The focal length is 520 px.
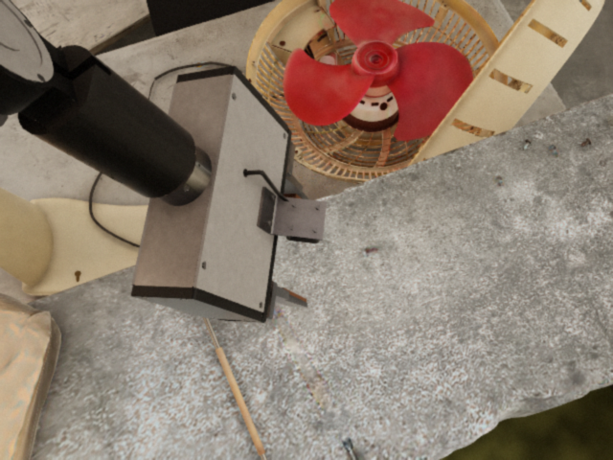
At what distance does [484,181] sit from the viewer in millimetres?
503

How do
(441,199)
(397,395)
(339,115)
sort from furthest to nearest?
(339,115) > (441,199) > (397,395)

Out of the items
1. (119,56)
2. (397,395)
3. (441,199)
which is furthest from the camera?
(119,56)

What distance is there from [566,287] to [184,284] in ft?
1.19

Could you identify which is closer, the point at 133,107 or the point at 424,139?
the point at 133,107

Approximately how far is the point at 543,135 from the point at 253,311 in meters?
0.36

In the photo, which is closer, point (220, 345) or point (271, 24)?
point (220, 345)

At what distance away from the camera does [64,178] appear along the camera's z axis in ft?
2.97

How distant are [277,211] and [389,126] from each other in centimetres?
57.3

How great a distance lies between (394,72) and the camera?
0.78m

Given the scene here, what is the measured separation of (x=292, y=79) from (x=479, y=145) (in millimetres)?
380

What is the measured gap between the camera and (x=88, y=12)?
1.34 m

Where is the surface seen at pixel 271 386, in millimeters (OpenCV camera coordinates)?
(-30, 134, 448)

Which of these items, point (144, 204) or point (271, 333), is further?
point (144, 204)

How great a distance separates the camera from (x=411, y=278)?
18.73 inches

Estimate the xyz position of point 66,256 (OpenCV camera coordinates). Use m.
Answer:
(-0.387, 0.042, 0.842)

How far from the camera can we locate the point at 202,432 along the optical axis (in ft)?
1.43

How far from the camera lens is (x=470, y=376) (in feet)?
1.48

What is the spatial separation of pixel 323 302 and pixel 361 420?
10.4cm

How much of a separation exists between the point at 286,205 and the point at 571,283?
291 millimetres

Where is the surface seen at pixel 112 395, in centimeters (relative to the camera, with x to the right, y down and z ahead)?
(-16.5, 14.0, 44.4)

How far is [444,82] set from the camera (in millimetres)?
778

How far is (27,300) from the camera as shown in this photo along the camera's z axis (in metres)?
0.84
